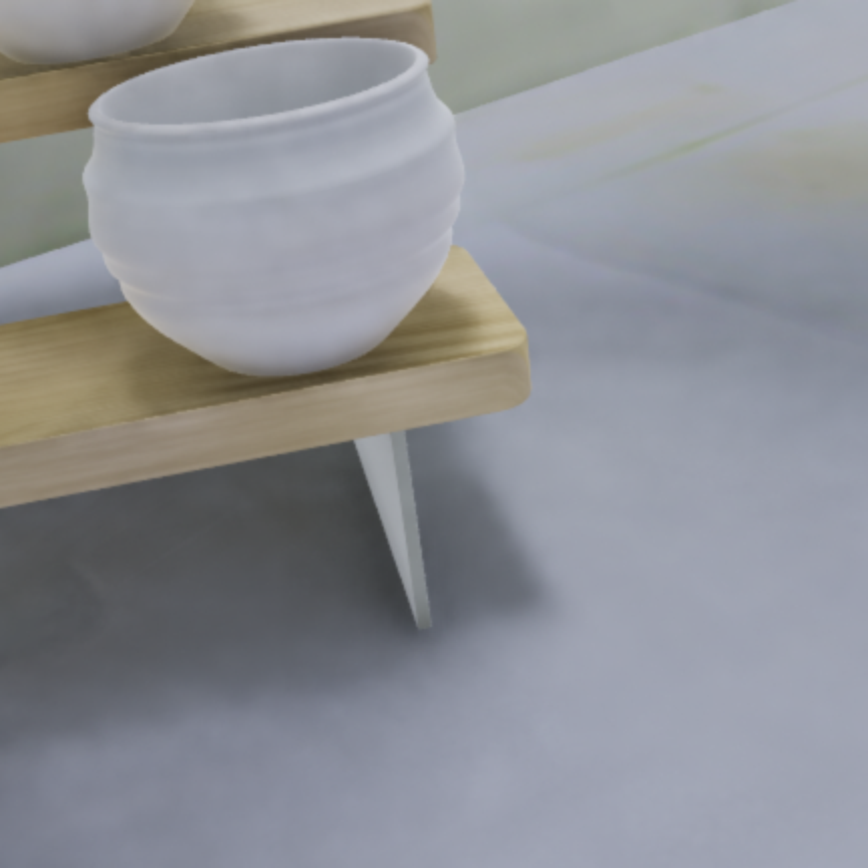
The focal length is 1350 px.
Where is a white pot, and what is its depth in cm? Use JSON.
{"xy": [242, 252], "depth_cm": 19.2}
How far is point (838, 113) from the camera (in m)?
0.462
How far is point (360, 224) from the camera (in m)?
0.193
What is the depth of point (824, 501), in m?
0.255
